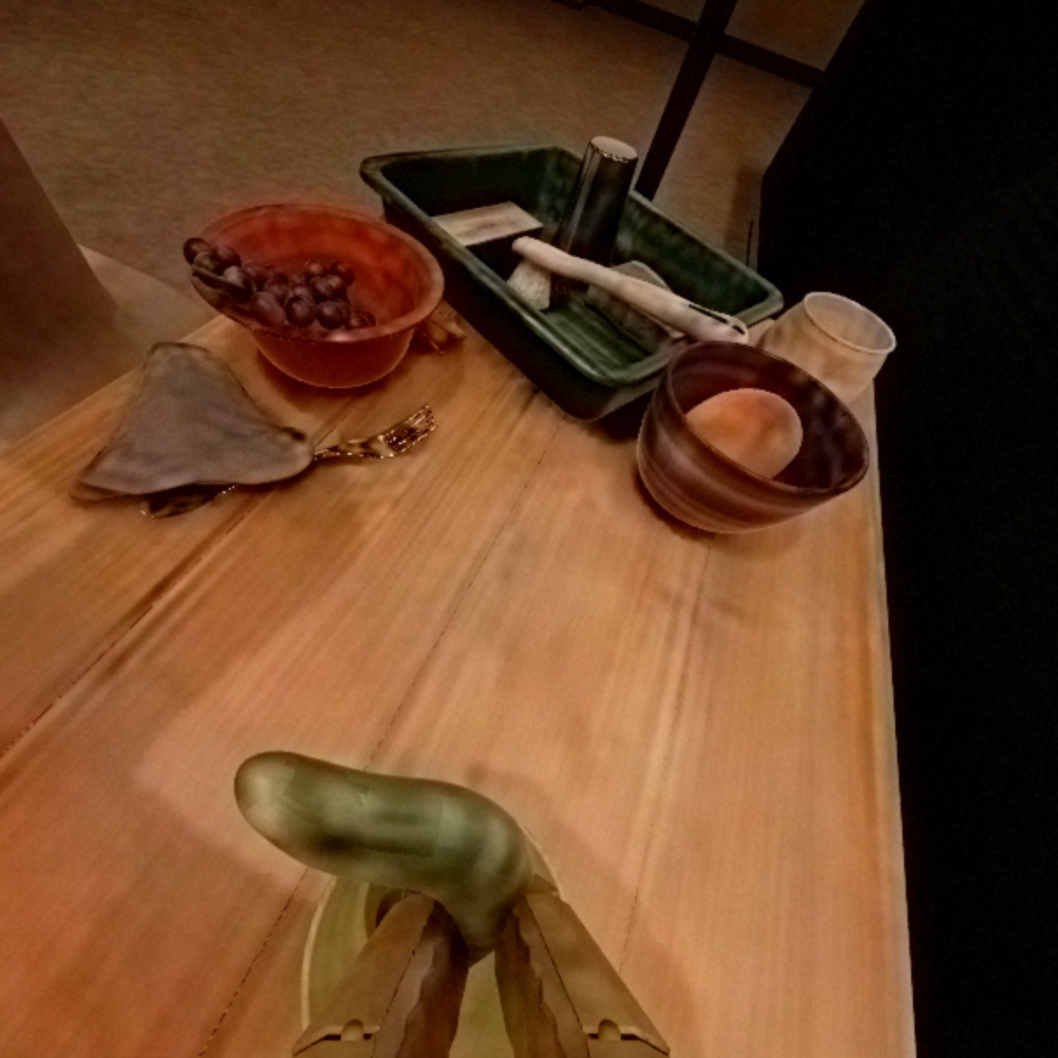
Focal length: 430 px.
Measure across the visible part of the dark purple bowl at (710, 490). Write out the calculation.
Actual size ≈ 14.0 cm
Opposite edges: (710, 531), (793, 364)
Apparent size = √((793 - 710)² + (531 - 364)²) = 186 px
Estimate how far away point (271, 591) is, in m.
0.252
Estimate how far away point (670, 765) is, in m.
0.245
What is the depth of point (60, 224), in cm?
41.1
